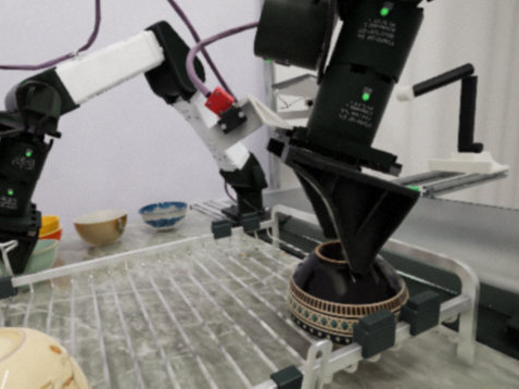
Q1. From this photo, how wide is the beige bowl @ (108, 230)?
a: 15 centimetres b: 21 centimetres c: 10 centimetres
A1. c

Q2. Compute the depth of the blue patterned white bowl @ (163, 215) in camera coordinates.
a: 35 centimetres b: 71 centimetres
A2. b

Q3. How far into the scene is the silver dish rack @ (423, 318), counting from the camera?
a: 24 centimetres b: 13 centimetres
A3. a

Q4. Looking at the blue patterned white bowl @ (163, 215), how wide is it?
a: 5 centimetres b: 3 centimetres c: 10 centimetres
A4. c

